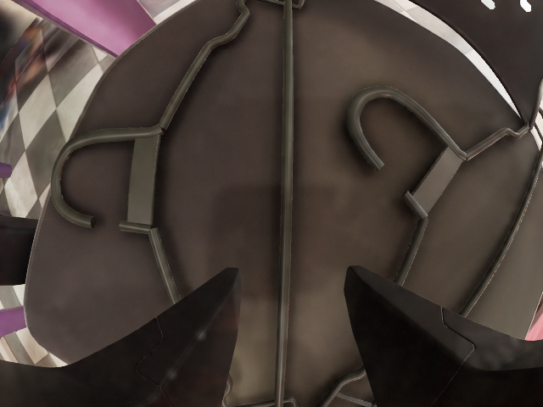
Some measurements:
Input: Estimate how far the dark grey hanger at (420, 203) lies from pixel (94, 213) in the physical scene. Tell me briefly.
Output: Around 8.2 inches.
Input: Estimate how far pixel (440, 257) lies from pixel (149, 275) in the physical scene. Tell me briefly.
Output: Around 7.6 inches.
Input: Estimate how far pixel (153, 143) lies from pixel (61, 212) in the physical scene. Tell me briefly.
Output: Around 3.2 inches.
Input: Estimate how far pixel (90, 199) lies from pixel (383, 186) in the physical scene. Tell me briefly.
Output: Around 7.6 inches.
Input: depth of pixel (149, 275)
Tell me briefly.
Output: About 5.4 inches.
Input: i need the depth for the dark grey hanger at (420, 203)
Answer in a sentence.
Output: I'd say 5.4 inches.
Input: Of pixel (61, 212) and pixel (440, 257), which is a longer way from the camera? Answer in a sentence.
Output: Pixel (440, 257) is more distant.
